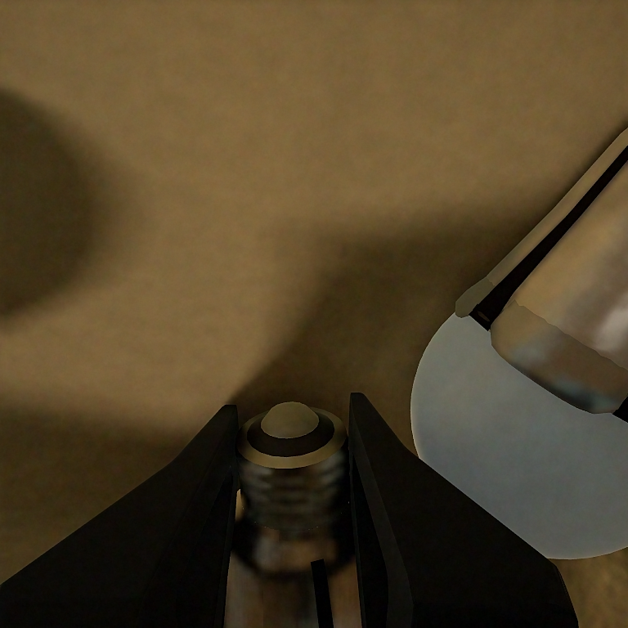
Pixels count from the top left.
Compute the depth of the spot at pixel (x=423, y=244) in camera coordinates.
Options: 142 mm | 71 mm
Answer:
142 mm
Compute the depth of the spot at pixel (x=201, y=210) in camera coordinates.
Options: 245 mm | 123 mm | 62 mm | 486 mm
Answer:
123 mm
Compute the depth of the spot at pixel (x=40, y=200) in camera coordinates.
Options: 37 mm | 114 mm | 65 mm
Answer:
114 mm
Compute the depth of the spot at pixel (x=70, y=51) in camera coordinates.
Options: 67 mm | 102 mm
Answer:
102 mm
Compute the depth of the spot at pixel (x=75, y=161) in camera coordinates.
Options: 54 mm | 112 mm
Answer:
112 mm
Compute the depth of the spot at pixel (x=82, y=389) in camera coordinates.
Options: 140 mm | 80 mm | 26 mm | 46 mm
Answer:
140 mm
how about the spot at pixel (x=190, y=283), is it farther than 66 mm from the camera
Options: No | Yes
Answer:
Yes
